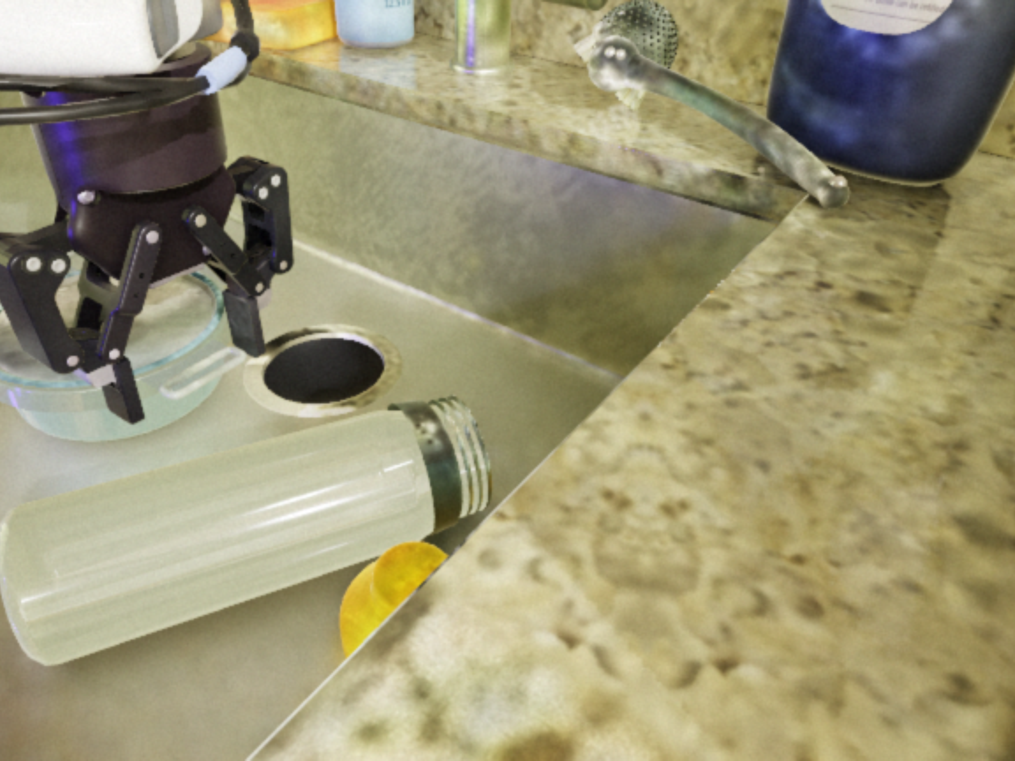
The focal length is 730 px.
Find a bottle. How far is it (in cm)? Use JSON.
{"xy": [69, 571], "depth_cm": 28.1}
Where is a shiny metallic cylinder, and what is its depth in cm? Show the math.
Position in the image: (494, 25)
Edges: (454, 38), (510, 38)
Span in the image = 510 − 454 = 56 px
Actual span ≈ 3.9 cm
Depth = focal length × actual span / span in the image = 730 × 3.9 / 56 = 50.8 cm
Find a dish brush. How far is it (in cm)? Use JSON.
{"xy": [642, 53], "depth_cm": 42.0}
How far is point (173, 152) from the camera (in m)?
0.295
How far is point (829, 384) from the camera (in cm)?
23.2
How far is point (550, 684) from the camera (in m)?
0.148
